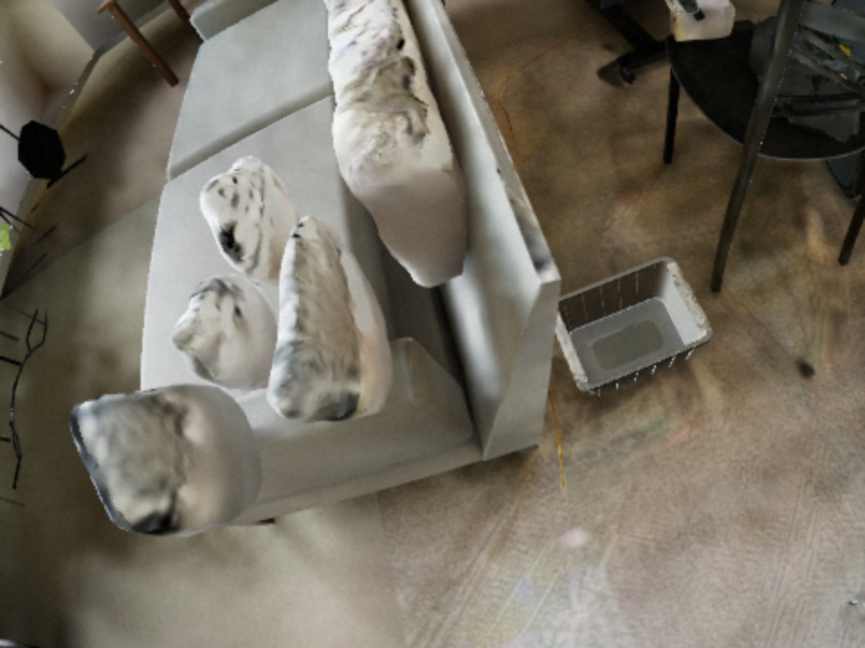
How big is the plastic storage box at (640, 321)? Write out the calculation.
Real span ≈ 33.2 cm
Edge pixels: (564, 352), (697, 299)
Apparent span = sqrt((697 - 564)^2 + (352 - 299)^2) = 143 px
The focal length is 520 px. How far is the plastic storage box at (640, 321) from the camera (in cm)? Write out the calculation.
Depth = focal length * real span / apparent span = 520 * 33.2 / 143 = 120.7 cm
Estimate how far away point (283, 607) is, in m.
1.18
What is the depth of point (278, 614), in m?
1.17
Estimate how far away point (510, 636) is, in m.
1.05
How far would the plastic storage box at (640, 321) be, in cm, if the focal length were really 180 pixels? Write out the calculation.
Depth = focal length * real span / apparent span = 180 * 33.2 / 143 = 41.8 cm
